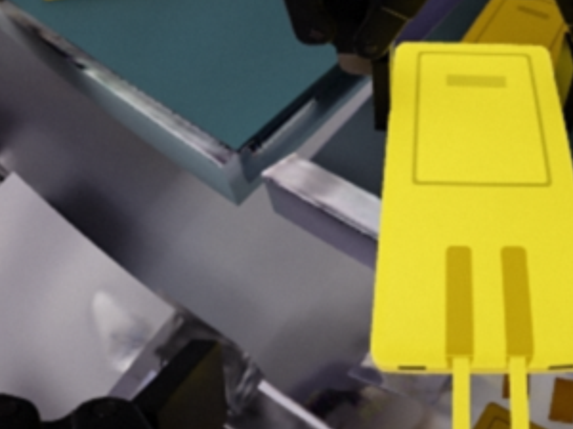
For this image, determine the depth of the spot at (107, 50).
16.6 inches.
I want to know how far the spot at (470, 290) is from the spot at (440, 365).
Around 0.9 inches, point to point.
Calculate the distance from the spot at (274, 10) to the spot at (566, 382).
14.8 inches
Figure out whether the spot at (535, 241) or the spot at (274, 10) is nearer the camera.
It looks like the spot at (535, 241) is nearer.
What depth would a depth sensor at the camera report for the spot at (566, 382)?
That's 16.5 inches.
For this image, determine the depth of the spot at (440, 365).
Around 6.2 inches.
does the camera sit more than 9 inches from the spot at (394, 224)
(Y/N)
N.
